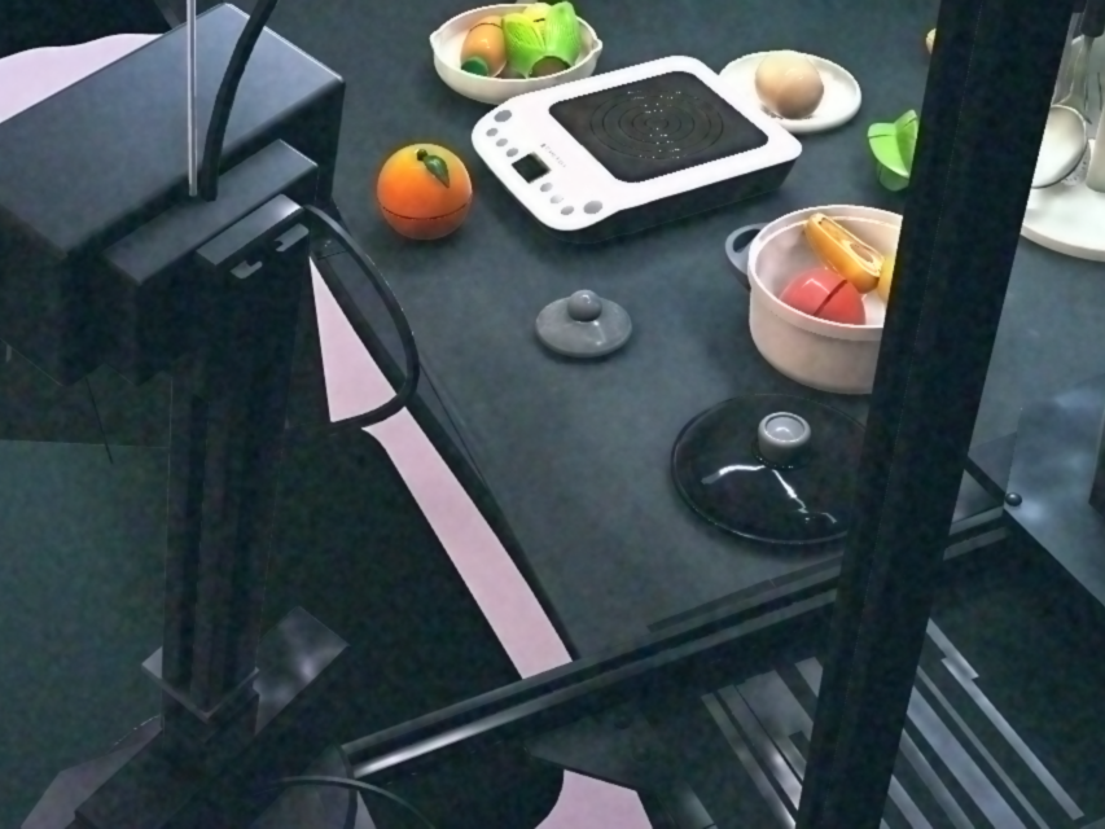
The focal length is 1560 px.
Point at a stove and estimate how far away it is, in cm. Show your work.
Location: (680, 132)
Endpoints: (500, 183), (766, 114)
Size in the image = √((766 - 500)² + (183 - 114)²) = 275 px
Physical size ≈ 18.8 cm
Depth = focal length · physical size / size in the image = 1560 · 18.8 / 275 = 106.6 cm
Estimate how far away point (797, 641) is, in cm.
74.2
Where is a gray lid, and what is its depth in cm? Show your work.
Location: (590, 315)
Endpoints: (569, 356), (598, 296)
Size in the image = √((598 - 569)² + (356 - 296)²) = 67 px
Physical size ≈ 3.9 cm
Depth = focal length · physical size / size in the image = 1560 · 3.9 / 67 = 90.8 cm
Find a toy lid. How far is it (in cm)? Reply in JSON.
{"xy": [801, 488], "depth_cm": 79.6}
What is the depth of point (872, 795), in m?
0.503
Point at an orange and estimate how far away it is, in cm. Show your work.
Location: (442, 188)
Endpoints: (378, 180), (470, 180)
Size in the image = 470 - 378 = 92 px
Physical size ≈ 5.7 cm
Depth = focal length · physical size / size in the image = 1560 · 5.7 / 92 = 96.7 cm
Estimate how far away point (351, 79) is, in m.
1.152
